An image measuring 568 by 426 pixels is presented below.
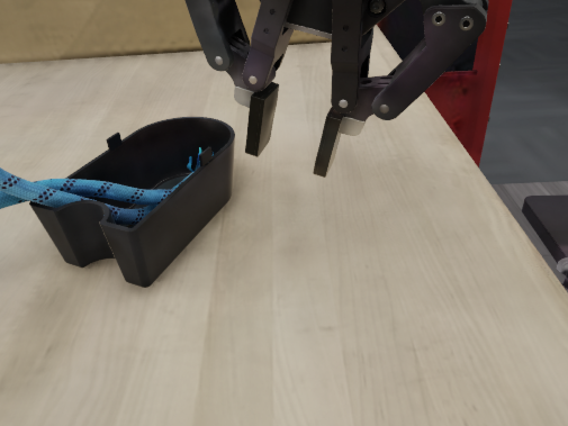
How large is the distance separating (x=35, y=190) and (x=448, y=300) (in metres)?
0.283

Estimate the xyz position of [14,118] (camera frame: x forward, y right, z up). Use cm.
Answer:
(63.8, -35.2, 12.3)

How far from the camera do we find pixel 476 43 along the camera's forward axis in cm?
148.1

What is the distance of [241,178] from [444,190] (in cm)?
18.6

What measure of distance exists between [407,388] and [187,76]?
1.935 feet

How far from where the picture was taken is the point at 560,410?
26.8 cm

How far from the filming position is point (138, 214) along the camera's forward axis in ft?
1.303

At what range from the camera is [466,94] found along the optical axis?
157.5 cm

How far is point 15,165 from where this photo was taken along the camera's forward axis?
0.525m

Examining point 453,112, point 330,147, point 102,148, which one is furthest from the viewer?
point 453,112

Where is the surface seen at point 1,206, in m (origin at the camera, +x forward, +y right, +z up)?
(0.331, -0.192, 0.005)

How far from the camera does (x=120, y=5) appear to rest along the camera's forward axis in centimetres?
80.3

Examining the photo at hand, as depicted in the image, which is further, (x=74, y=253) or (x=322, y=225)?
(x=322, y=225)

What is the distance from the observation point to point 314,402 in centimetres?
27.5

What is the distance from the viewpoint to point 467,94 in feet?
5.168

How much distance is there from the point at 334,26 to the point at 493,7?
1.428m

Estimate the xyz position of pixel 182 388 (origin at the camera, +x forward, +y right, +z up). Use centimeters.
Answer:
(28.4, -5.8, -10.0)

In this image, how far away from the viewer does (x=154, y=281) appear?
36.2 cm

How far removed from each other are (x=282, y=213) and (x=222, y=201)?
0.053 metres

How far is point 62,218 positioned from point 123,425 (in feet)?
0.494

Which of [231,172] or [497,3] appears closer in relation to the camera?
[231,172]

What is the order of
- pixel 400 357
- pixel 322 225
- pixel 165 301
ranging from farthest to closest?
pixel 322 225 > pixel 165 301 > pixel 400 357
